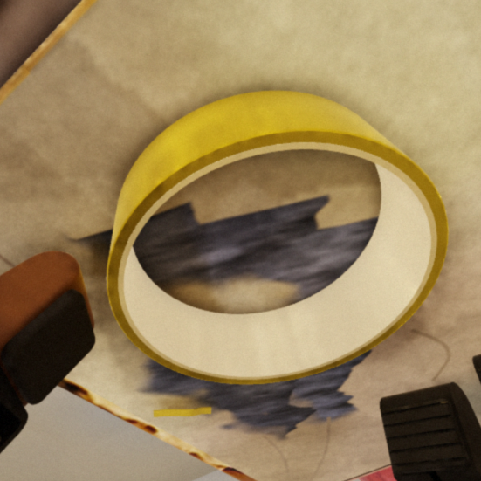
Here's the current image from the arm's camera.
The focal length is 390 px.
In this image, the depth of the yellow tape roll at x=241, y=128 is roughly 7.4 centimetres.
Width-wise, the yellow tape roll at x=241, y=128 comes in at 7.7 centimetres.
